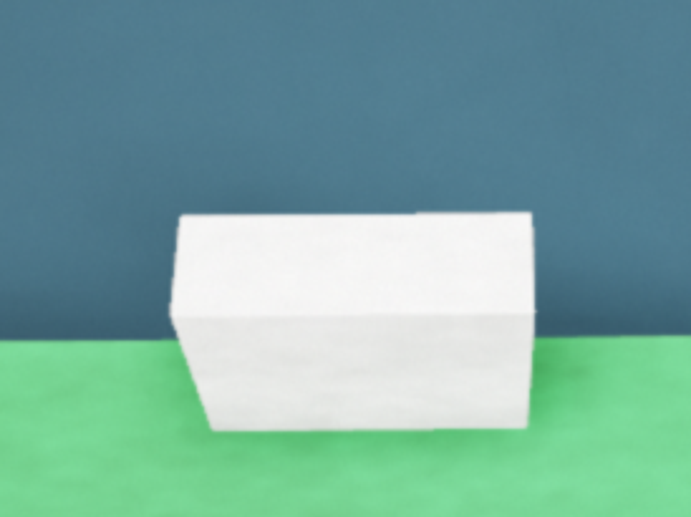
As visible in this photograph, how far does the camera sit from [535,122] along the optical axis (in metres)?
0.24

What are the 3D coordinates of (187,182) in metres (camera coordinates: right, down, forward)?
(-0.024, -0.012, 0.239)

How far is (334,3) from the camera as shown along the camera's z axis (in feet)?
0.79

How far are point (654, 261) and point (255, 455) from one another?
4.24 inches

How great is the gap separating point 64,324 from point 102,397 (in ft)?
0.31

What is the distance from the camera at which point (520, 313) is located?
0.403ft

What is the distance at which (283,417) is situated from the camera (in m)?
0.14

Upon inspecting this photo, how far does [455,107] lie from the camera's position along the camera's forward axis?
23.7cm

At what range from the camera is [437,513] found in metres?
0.14

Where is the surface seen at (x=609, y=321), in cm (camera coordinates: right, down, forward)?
(4.1, 1.0, 23.1)

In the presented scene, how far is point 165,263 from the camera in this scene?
0.782ft

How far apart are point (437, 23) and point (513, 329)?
0.400ft

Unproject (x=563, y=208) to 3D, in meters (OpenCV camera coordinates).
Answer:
(0.034, -0.008, 0.234)

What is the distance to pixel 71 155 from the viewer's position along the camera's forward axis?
242 millimetres

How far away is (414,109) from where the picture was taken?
23.8 cm
